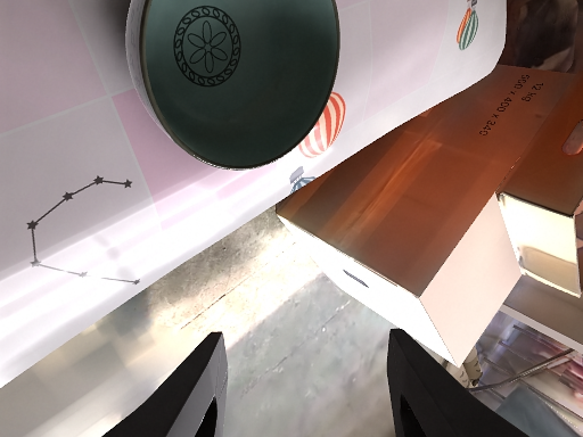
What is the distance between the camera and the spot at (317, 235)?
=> 34.8 in.
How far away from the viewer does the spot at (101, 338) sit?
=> 32.1 in.
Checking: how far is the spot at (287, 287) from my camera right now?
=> 43.4 in.
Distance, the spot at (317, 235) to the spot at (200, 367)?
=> 31.4 in.
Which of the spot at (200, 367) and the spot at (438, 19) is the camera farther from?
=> The spot at (438, 19).
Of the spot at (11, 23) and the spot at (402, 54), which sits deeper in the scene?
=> The spot at (402, 54).
